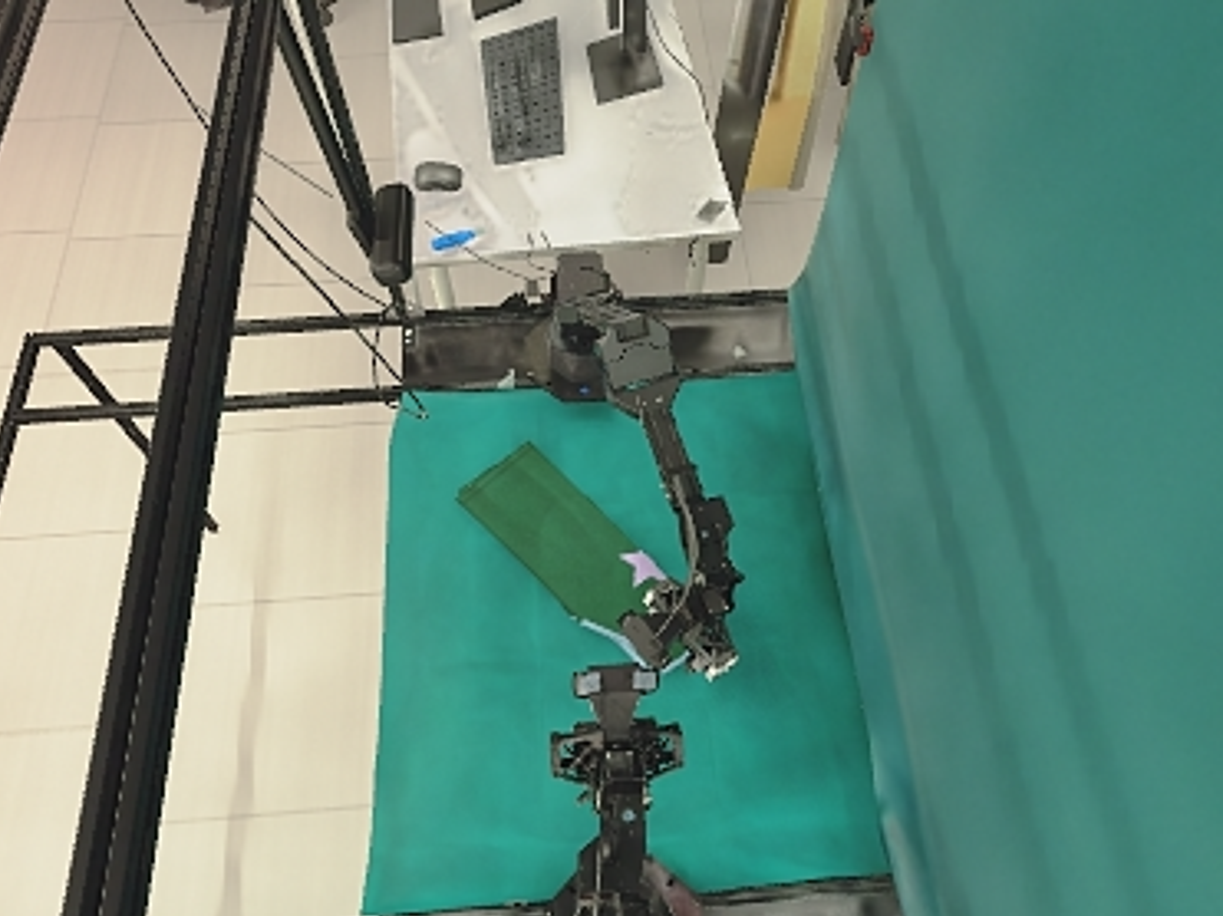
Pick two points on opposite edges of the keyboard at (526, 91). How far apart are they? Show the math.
Real size ≈ 16.2 cm
Opposite edges: (485, 96), (560, 87)
Size in pixels = sqrt((560 - 485)^2 + (96 - 87)^2) = 76 px
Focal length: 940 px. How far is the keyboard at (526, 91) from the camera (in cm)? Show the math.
Distance from the camera = focal length * real size / size in pixels = 940 * 16.2 / 76 = 200.4 cm
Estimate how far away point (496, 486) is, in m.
1.55
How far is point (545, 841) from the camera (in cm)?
129.8
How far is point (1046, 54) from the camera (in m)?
0.81
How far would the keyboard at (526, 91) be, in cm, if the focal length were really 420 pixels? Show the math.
Distance from the camera = focal length * real size / size in pixels = 420 * 16.2 / 76 = 89.5 cm
